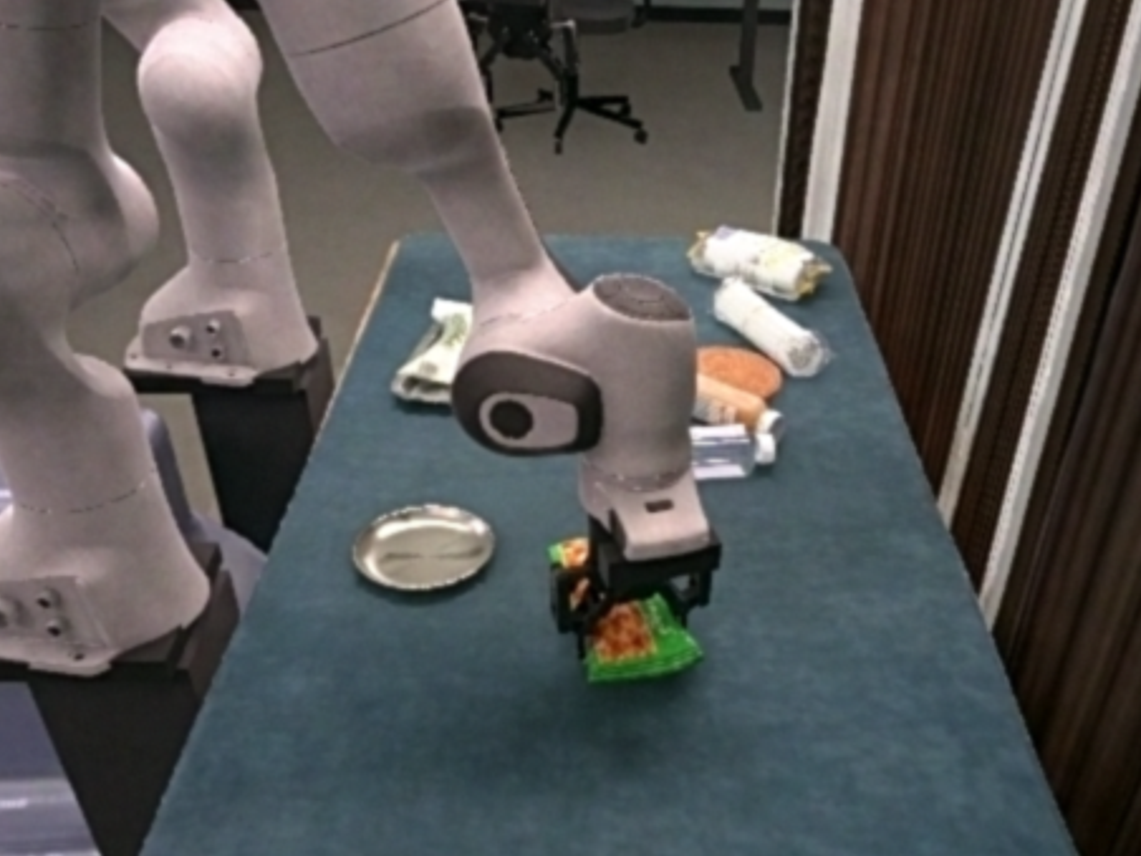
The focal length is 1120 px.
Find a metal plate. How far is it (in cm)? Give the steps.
Position in the image: (465, 544)
Endpoints: (354, 549), (491, 549)
Apparent span = 491 - 354 = 137 px
Physical span: about 13.4 cm
Distance = focal length * physical span / apparent span = 1120 * 13.4 / 137 = 109.5 cm
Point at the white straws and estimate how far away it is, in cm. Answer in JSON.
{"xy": [773, 332], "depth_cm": 146.5}
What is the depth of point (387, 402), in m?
1.355
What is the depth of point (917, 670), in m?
1.016
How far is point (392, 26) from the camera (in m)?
0.641
